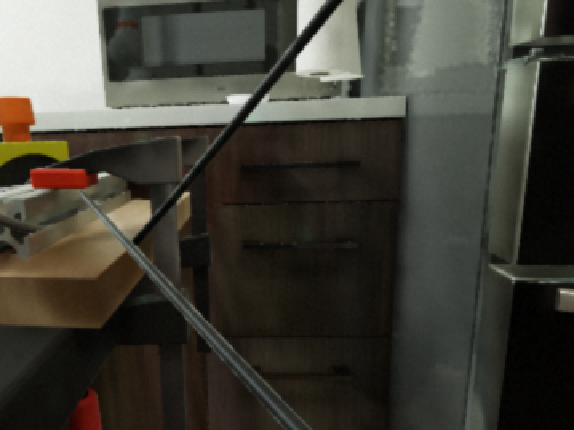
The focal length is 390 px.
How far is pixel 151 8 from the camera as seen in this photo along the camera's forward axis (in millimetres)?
888

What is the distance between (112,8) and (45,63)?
50.6cm

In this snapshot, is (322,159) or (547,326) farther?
(322,159)

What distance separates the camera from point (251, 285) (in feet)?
2.67

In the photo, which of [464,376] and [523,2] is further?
[464,376]

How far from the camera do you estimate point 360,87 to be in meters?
1.04

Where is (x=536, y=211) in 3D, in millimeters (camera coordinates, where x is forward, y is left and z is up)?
(513, -271, 5)

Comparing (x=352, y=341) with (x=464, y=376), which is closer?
(x=464, y=376)

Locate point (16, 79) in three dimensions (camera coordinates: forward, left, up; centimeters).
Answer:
(117.0, 94.7, 47.8)

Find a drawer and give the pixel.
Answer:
[350, 167]

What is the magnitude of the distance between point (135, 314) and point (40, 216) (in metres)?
0.10

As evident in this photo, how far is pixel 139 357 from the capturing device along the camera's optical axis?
0.81 meters

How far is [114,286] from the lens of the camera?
0.21 meters

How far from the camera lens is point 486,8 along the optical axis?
0.55 meters

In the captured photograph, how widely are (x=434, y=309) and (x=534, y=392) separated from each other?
6.91 inches

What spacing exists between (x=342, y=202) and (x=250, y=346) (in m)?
0.36

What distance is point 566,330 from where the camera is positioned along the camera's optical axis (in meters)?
0.55

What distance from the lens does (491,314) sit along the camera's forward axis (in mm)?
573
